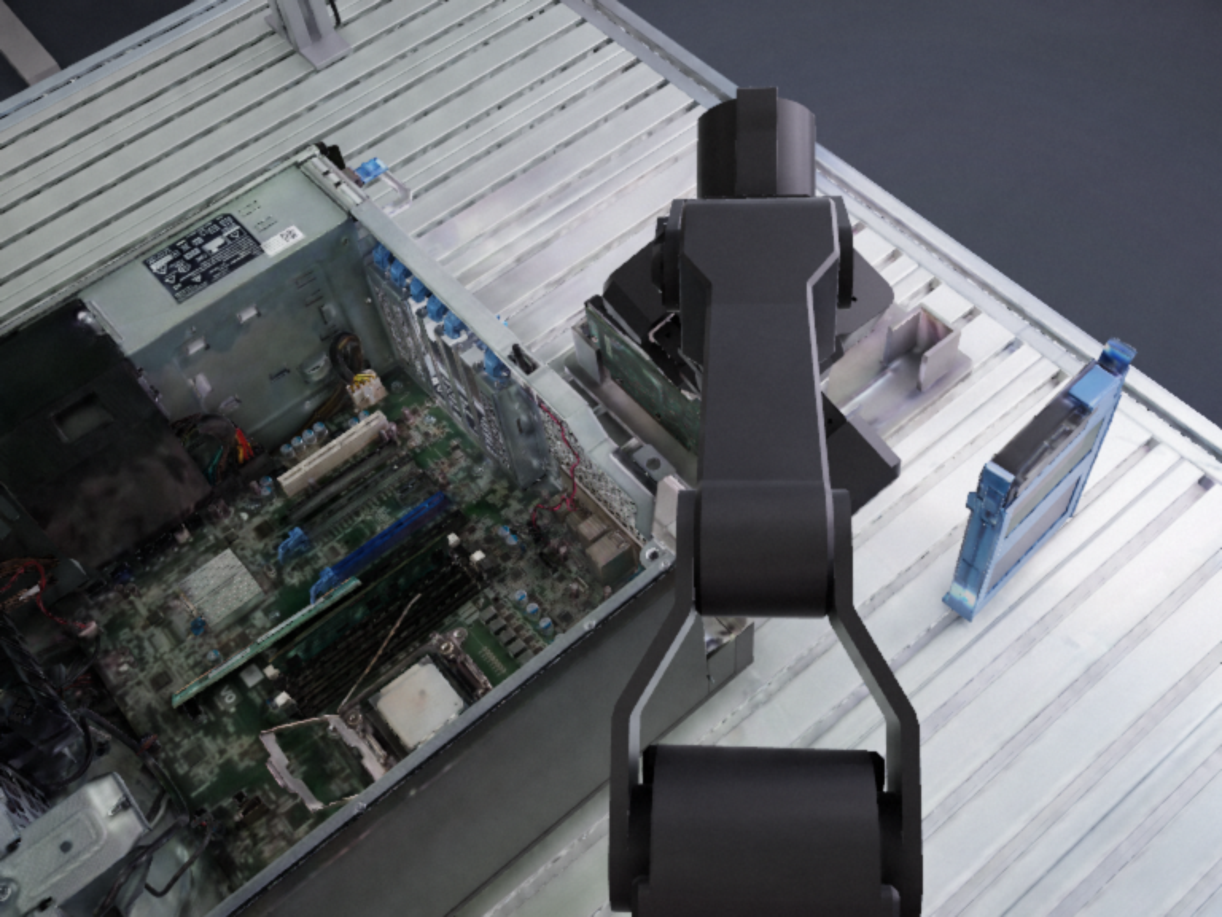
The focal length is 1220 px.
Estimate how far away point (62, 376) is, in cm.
72.6
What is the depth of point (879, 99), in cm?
224.7
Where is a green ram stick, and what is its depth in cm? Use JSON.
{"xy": [330, 597], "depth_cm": 77.8}
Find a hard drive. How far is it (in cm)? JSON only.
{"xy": [1057, 438], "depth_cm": 66.4}
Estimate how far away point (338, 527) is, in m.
0.82
